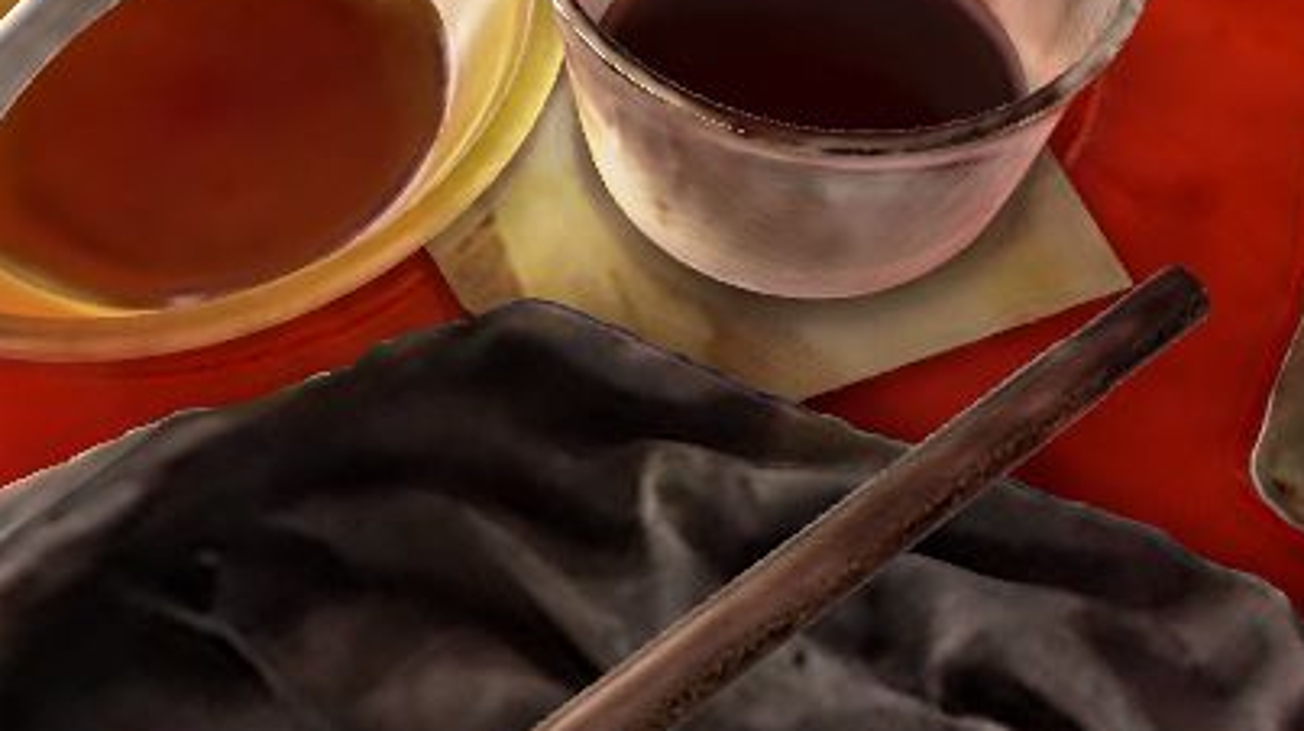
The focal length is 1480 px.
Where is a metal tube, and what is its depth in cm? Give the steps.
Location: (674, 671)
Opposite edges: (734, 579), (782, 645)
Span in pixels = sqrt((782 - 734)**2 + (645 - 579)**2) = 82 px
Real span ~ 1.2 cm
Depth = focal length * real span / span in pixels = 1480 * 1.2 / 82 = 21.7 cm
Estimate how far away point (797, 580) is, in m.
0.23
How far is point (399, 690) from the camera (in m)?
0.23
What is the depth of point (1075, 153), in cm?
31.9
